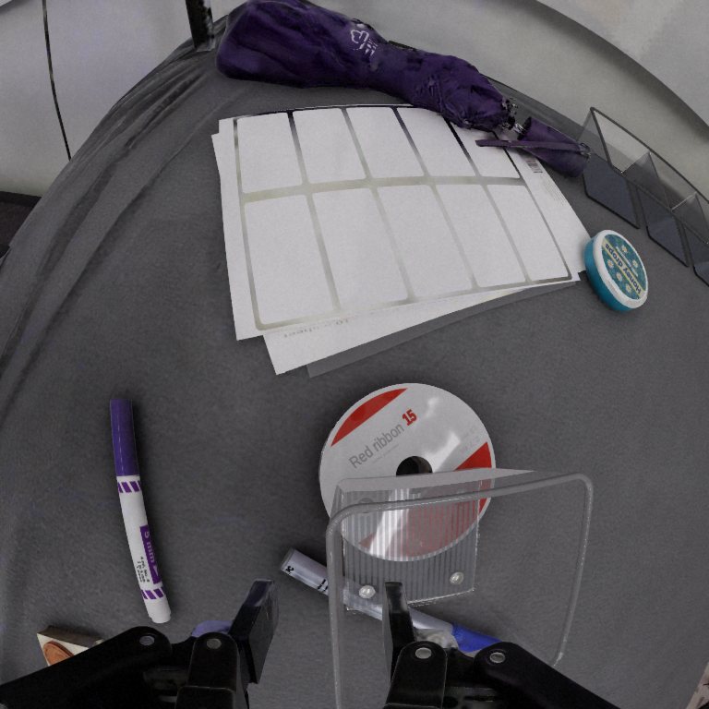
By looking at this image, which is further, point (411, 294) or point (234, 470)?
point (411, 294)

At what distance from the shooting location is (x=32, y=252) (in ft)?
0.63

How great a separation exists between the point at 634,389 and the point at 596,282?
4.00 inches

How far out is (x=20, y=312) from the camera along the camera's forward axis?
181 millimetres

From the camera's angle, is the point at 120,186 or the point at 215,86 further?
the point at 215,86

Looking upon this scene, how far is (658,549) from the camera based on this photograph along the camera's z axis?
0.21m

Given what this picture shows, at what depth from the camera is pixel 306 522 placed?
0.19 meters

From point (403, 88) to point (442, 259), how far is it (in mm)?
196

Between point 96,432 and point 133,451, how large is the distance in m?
0.04

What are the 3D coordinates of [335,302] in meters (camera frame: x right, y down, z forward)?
(-0.012, -0.033, 0.221)

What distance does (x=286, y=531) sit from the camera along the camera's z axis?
0.605ft

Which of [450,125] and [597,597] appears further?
[450,125]

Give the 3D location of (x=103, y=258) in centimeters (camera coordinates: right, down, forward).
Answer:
(-18.4, -7.1, 20.8)

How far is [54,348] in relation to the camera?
18.8 cm

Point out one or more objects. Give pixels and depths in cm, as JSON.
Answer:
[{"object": "white label sheets", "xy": [313, 225], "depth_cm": 23.4}, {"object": "marker", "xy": [301, 570], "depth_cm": 16.6}, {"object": "purple umbrella", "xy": [310, 39], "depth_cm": 22.6}]

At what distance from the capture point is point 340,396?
0.21 m

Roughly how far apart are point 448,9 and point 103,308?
0.47m

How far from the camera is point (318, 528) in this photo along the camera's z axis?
0.19 m
